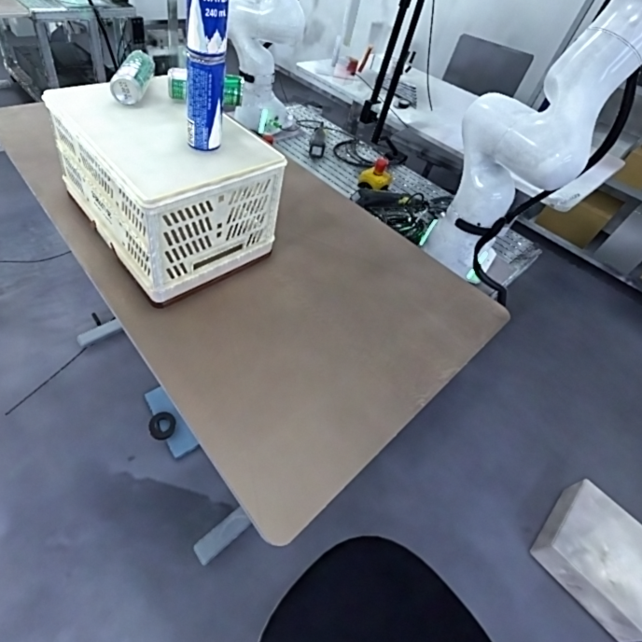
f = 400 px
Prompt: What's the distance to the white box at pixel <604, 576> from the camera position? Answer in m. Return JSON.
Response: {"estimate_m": 1.35}

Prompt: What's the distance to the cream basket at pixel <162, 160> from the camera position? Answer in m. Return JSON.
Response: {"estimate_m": 0.52}

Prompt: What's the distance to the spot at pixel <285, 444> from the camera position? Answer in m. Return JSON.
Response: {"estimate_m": 0.54}

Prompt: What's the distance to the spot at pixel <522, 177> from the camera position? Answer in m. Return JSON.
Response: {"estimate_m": 0.77}

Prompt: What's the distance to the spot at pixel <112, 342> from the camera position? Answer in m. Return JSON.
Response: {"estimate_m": 1.52}

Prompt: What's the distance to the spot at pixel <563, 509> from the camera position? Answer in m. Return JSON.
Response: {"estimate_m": 1.49}

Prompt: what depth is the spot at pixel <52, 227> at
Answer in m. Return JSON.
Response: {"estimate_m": 1.81}

